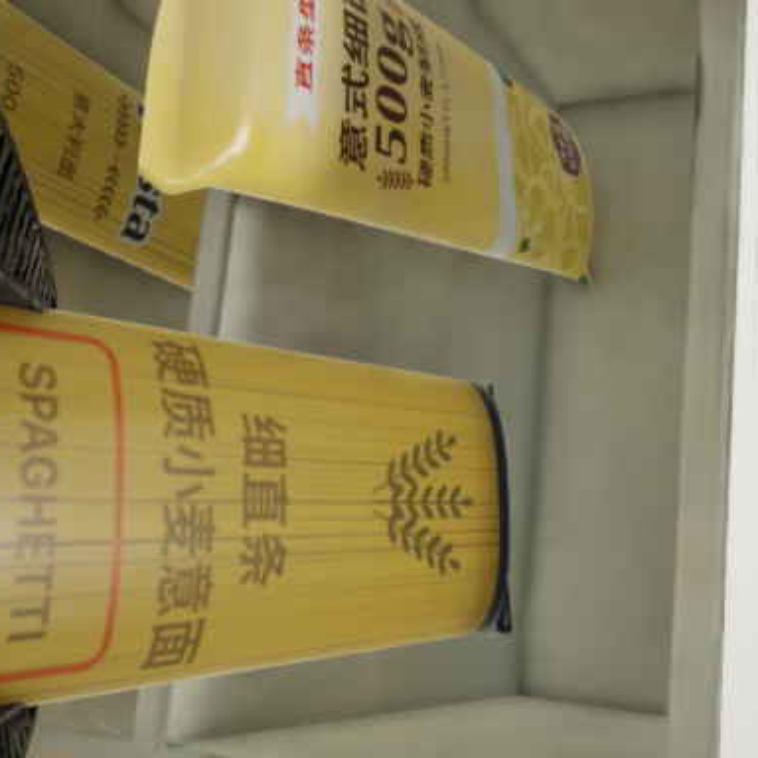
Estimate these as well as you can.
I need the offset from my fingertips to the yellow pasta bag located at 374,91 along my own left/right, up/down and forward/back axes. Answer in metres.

Right by 0.043 m, up by 0.134 m and forward by 0.133 m

